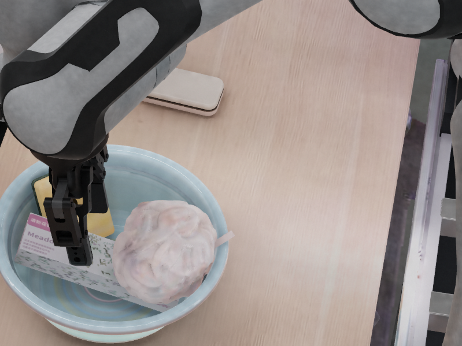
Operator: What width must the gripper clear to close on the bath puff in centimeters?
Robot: 9 centimetres.
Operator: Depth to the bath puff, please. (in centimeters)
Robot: 196 centimetres.
